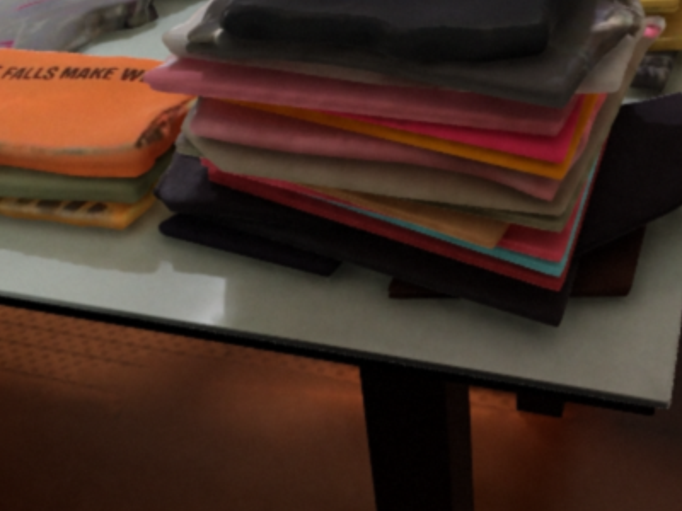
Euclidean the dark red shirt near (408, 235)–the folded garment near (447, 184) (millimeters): 67
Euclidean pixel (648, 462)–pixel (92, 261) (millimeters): 1022
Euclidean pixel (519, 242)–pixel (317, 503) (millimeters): 981
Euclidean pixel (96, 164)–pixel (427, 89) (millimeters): 295
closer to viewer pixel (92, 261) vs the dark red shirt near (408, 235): dark red shirt near (408, 235)
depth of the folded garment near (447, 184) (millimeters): 589
